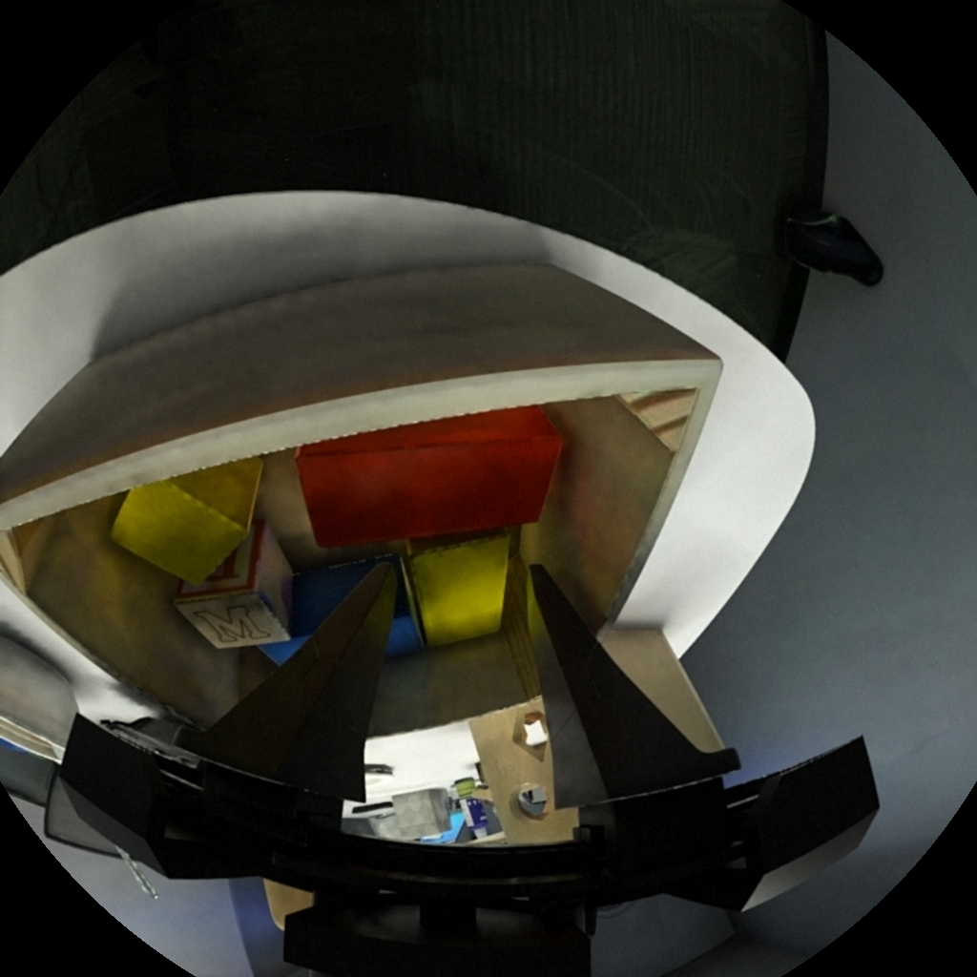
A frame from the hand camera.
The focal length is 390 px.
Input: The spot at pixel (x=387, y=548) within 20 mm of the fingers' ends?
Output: nope
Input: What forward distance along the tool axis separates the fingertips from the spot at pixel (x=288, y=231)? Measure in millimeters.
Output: approximately 17 mm
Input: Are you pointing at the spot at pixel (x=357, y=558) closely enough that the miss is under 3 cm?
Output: nope
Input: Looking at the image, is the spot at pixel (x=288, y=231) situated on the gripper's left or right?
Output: left
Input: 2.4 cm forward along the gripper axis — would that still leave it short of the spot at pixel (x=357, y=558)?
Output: nope
